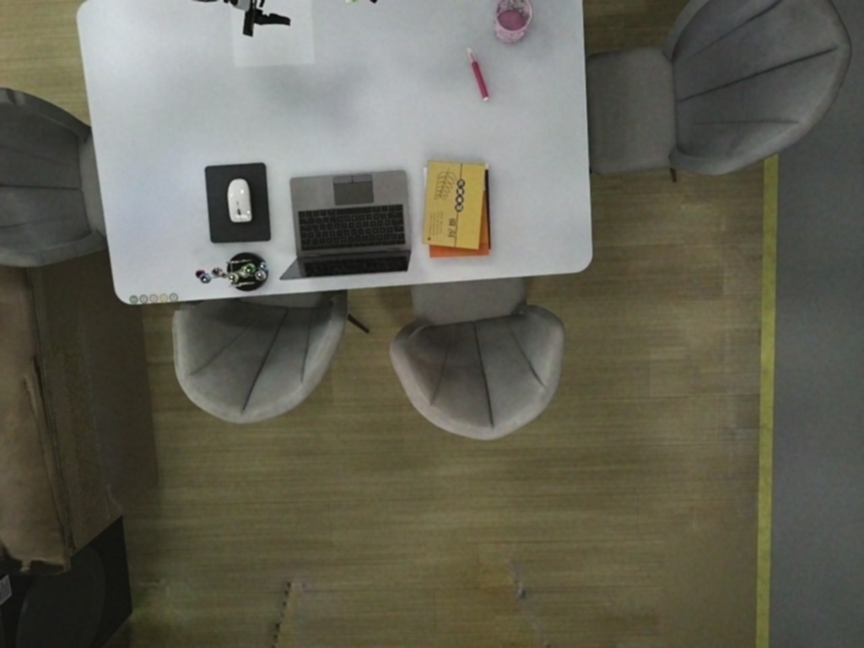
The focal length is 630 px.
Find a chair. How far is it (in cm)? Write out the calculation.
Pixel: (467, 387)
Edge pixels: (393, 366), (563, 354)
Size in the image = sqrt((563 - 393)**2 + (366 - 354)**2) = 170 px
True size ~ 43.4 cm
Distance from the camera = focal length * true size / size in the image = 630 * 43.4 / 170 = 160.8 cm
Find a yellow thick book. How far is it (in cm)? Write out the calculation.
Pixel: (456, 202)
Edge pixels: (449, 246), (456, 162)
Size in the image = sqrt((456 - 449)**2 + (246 - 162)**2) = 84 px
True size ~ 20.1 cm
Distance from the camera = focal length * true size / size in the image = 630 * 20.1 / 84 = 150.8 cm
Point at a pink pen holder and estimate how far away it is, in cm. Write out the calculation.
Pixel: (511, 18)
Edge pixels: (494, 21), (530, 21)
Size in the image = 530 - 494 = 36 px
True size ~ 8.3 cm
Distance from the camera = focal length * true size / size in the image = 630 * 8.3 / 36 = 145.2 cm
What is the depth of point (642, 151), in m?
1.845
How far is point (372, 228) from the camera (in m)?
1.607
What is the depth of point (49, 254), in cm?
169.9
